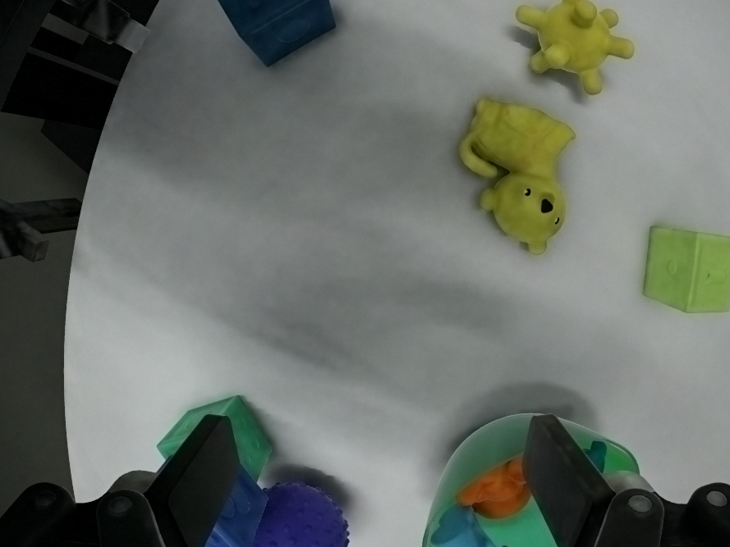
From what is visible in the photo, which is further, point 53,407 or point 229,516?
point 53,407

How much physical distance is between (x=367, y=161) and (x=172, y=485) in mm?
205

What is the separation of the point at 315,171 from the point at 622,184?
0.22m

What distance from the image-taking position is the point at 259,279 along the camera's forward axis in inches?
9.61

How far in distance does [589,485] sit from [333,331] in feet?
0.66

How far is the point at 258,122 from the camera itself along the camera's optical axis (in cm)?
22.5

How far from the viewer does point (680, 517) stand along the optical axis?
0.146 ft

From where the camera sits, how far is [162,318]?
25.4 cm

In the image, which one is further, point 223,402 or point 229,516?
point 223,402

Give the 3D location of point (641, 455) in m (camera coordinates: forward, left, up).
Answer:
(0.258, -0.264, -0.176)

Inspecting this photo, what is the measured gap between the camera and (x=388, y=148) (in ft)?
0.74

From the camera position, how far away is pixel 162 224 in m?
0.24

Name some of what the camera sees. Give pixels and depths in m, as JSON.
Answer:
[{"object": "yellow animal figurine", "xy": [528, 213], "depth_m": 0.190}, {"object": "lime green cube", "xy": [688, 286], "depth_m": 0.179}, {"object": "light blue toy", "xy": [468, 535], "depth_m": 0.179}, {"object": "dark blue cube", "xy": [273, 30], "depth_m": 0.180}, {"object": "purple ball", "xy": [294, 519], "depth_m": 0.212}, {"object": "yellow microbe shaped toy", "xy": [575, 18], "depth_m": 0.148}]

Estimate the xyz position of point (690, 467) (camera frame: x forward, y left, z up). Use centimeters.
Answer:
(26.1, -36.0, -21.7)

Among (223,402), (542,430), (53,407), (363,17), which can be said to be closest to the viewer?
(542,430)

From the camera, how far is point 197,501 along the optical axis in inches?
2.77

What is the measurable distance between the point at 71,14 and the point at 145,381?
0.929 ft

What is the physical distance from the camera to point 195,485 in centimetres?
7.1
